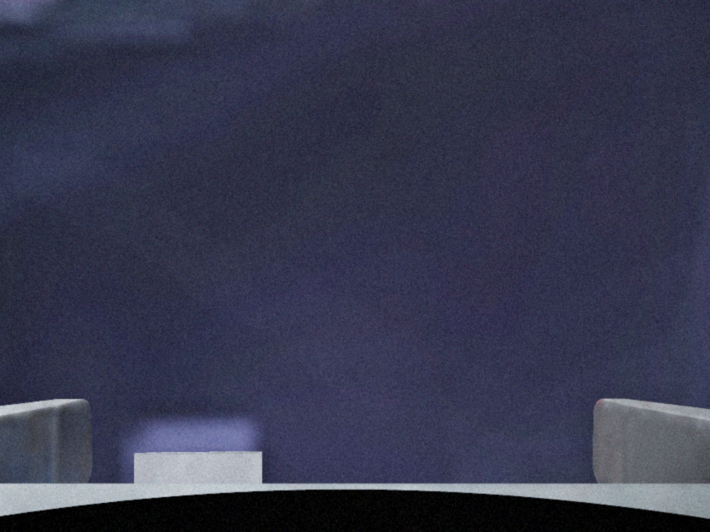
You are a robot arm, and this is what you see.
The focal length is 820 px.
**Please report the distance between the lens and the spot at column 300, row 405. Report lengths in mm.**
around 159 millimeters

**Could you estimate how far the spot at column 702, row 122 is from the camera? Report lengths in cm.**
around 15.6 centimeters

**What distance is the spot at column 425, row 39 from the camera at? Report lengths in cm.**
around 15.5 centimeters

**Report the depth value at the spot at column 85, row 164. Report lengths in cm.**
around 15.5 centimeters

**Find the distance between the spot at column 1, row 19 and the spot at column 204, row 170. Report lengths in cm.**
around 4.7 centimeters

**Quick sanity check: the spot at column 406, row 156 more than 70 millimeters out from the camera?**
yep

